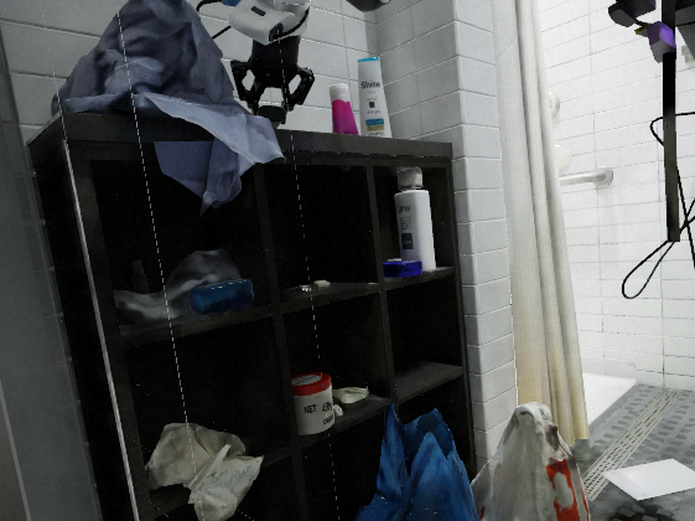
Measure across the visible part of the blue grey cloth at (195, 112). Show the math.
Actual span ≈ 27.8 cm
Opposite edges: (98, 42), (265, 162)
Span in pixels = √((265 − 98)² + (162 − 42)²) = 206 px
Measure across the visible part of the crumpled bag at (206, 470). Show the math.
Actual span ≈ 16.1 cm
Opposite edges: (158, 440), (245, 495)
Span in pixels = √((245 − 158)² + (495 − 440)²) = 103 px
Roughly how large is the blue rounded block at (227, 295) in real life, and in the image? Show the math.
Actual span ≈ 9.9 cm
Opposite edges: (189, 303), (252, 291)
Span in pixels = √((252 − 189)² + (303 − 291)²) = 64 px
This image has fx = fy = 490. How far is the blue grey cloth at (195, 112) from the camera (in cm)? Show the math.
Distance from the camera = focal length × actual span / span in pixels = 490 × 27.8 / 206 = 66.1 cm
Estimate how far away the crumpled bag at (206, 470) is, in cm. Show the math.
Distance from the camera = focal length × actual span / span in pixels = 490 × 16.1 / 103 = 76.6 cm
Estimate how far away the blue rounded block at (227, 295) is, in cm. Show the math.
Distance from the camera = focal length × actual span / span in pixels = 490 × 9.9 / 64 = 75.8 cm
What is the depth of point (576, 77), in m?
1.961
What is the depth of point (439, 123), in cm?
115.9
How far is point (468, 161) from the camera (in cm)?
113.2
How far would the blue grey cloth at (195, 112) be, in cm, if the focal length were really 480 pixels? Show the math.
Distance from the camera = focal length × actual span / span in pixels = 480 × 27.8 / 206 = 64.8 cm
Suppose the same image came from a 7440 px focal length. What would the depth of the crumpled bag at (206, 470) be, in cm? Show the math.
Distance from the camera = focal length × actual span / span in pixels = 7440 × 16.1 / 103 = 1163.0 cm
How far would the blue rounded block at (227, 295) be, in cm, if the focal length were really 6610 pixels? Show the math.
Distance from the camera = focal length × actual span / span in pixels = 6610 × 9.9 / 64 = 1022.5 cm
